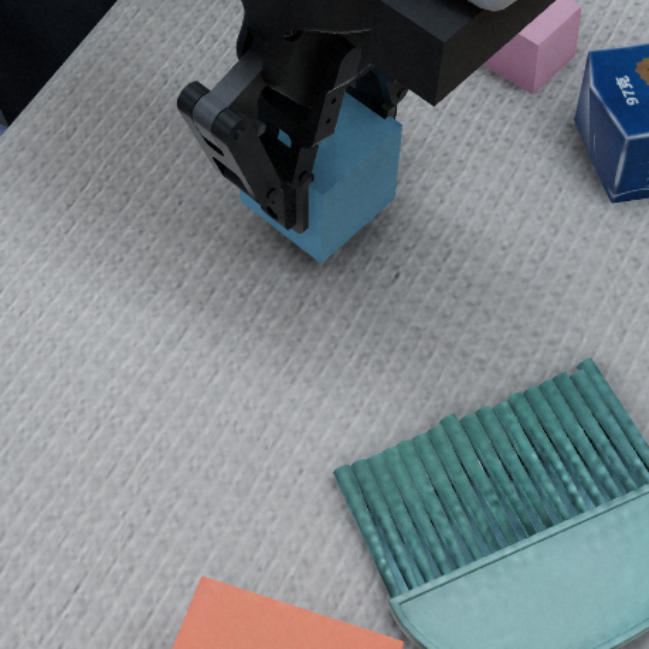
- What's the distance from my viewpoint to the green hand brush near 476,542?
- 41.3 cm
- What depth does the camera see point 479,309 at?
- 47.3 cm
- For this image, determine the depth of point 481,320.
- 47.0 cm
